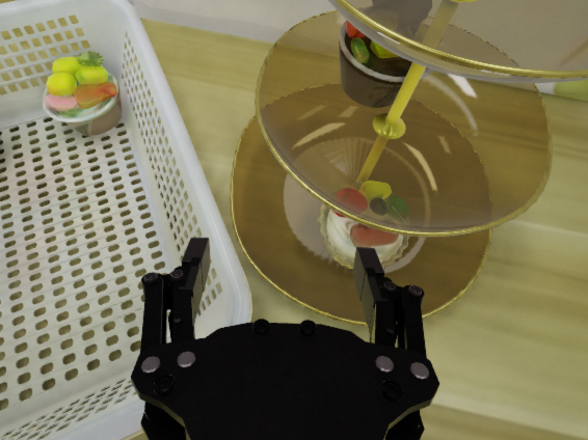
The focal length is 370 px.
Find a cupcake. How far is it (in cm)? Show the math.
Location: (82, 90)
Edge pixels: (69, 57), (91, 134)
Apparent size = sqrt((91 - 69)**2 + (134 - 57)**2) = 80 px
Physical size ~ 7.3 cm
Depth = focal length * physical size / apparent size = 370 * 7.3 / 80 = 33.8 cm
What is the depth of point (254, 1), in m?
0.443
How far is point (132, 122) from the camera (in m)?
0.359
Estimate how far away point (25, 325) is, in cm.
28.5
